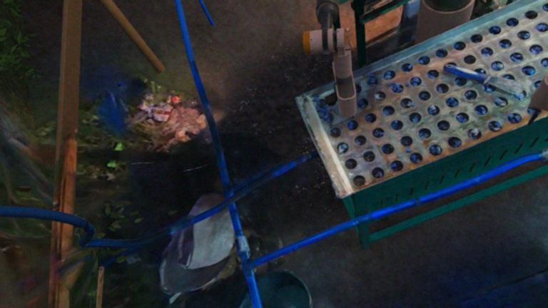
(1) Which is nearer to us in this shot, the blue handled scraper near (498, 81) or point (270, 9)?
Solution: blue handled scraper near (498, 81)
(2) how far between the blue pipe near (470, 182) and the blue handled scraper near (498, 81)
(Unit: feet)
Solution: 1.0
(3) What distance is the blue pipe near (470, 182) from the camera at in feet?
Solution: 3.4
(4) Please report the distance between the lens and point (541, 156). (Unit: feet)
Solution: 3.3
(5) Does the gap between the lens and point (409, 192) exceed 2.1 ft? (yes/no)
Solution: Yes.
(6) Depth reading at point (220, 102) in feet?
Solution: 7.8
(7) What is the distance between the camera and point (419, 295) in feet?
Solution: 5.4
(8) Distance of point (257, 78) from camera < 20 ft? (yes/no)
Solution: Yes.
